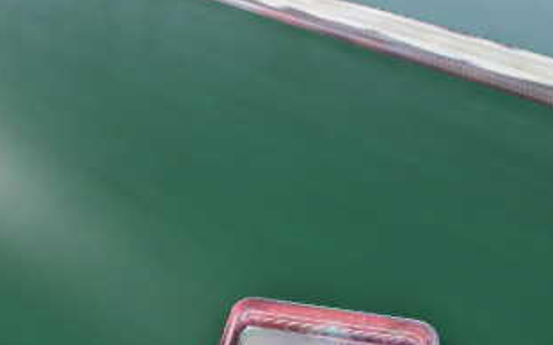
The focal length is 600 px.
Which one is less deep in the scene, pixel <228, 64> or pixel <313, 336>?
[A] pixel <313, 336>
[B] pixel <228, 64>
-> [A]
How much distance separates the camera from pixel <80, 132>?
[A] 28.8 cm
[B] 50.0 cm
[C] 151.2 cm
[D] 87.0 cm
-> [A]
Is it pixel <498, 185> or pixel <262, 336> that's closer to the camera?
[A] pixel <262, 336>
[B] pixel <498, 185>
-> [A]
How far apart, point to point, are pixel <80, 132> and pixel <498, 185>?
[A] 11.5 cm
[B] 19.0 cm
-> [B]
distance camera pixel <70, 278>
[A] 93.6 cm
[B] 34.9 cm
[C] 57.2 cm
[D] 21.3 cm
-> [D]
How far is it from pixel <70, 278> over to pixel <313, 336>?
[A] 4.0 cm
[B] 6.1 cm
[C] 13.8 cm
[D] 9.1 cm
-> [D]
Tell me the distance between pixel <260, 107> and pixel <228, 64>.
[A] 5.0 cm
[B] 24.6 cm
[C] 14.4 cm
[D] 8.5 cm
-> [A]
